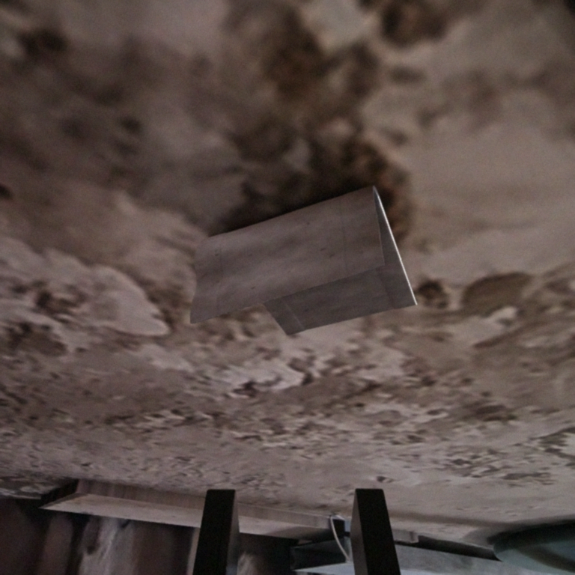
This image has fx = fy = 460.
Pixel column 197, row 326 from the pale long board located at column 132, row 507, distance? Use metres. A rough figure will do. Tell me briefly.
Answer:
Roughly 0.32 metres.
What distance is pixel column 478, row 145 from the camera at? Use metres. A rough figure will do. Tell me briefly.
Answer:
Somewhere near 0.12 metres.
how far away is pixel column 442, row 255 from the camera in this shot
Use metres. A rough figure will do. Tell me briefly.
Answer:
The depth is 0.16 metres.
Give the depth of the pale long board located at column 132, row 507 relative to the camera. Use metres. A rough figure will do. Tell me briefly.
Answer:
It's about 0.43 metres away.
